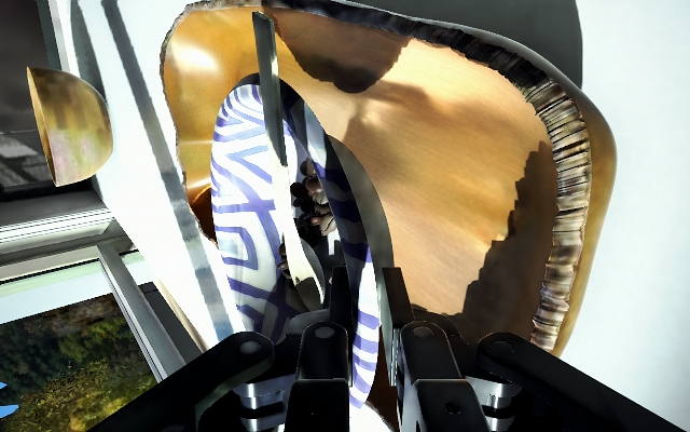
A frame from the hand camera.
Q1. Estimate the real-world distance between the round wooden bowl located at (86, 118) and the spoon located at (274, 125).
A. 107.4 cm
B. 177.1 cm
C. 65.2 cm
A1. A

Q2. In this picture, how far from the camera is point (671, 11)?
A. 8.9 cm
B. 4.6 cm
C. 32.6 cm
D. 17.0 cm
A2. D

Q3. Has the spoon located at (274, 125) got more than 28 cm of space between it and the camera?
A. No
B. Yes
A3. A

